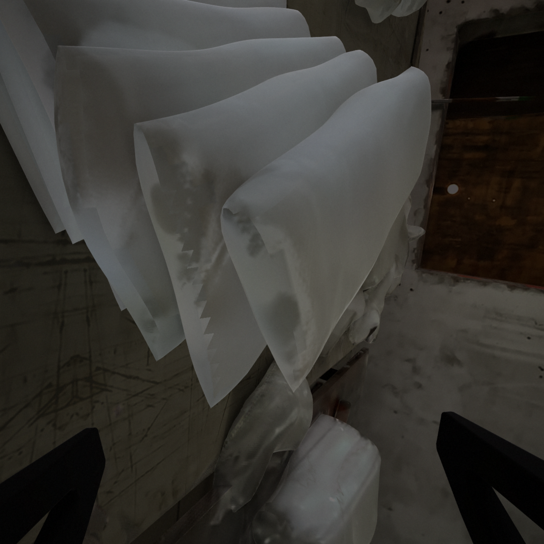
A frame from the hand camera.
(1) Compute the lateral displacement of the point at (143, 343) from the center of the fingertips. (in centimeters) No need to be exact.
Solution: 14 centimeters to the left
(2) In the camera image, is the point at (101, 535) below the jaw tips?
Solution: yes
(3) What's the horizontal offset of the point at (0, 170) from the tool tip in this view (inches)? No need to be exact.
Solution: 8 inches to the left
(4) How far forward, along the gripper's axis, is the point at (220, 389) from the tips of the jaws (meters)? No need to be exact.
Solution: 0.11 meters
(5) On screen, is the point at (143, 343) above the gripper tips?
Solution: yes
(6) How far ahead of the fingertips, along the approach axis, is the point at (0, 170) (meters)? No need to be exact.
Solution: 0.20 meters
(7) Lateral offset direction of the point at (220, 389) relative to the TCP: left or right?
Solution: left
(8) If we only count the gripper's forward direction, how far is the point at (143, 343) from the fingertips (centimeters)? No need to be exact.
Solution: 28 centimeters
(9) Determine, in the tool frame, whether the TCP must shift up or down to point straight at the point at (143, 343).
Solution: down
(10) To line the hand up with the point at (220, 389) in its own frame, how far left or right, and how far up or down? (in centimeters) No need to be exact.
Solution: 3 centimeters to the left, 7 centimeters down
